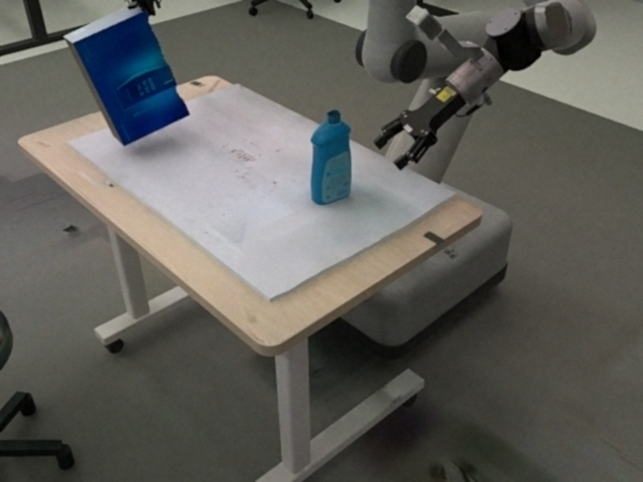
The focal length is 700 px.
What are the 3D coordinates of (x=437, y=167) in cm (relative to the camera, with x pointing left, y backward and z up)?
(-31.7, -191.4, 20.2)

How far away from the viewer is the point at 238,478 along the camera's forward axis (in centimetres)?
168.5

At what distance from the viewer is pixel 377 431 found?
179.5 cm

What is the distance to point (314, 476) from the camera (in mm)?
1688

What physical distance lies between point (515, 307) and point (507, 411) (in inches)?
16.65

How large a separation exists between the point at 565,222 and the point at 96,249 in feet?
5.484

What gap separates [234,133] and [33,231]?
46.65 inches

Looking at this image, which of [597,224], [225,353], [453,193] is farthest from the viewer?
[597,224]

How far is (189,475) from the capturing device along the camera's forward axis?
169.3cm

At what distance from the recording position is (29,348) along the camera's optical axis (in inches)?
80.52

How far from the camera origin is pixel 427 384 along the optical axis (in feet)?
6.308

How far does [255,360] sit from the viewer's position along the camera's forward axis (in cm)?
199.9

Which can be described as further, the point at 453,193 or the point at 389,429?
the point at 389,429

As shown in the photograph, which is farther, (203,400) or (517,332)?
(517,332)

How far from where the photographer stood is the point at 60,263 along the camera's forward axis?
2.373 m

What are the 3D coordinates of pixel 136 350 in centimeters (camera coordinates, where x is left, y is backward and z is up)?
(53.8, -203.5, -31.9)

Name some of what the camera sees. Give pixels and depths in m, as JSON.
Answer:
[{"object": "blue bottle", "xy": [333, 188], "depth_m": 1.427}, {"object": "black round stool", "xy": [50, 446], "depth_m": 1.675}, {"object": "open blue cardboard box", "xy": [131, 101], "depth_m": 1.535}]

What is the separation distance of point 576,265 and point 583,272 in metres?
0.040
